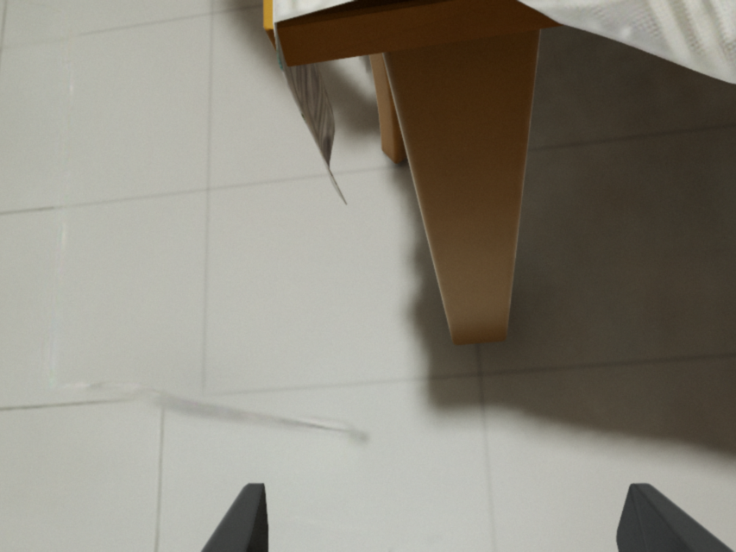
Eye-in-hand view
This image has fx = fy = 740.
[INFO] camera range to the surface at (x=668, y=128): 987 mm
[INFO] the surface at (x=198, y=417) z distance from camera: 976 mm
[INFO] foreground pick, the surface at (x=574, y=103) vs the surface at (x=30, y=77): The surface at (x=574, y=103)
[INFO] depth to the surface at (x=294, y=424): 954 mm
[INFO] depth to the surface at (x=387, y=174): 1031 mm
[INFO] the surface at (x=223, y=495) observed depth: 943 mm
[INFO] the surface at (x=198, y=417) ↔ the surface at (x=387, y=174) distance: 416 mm
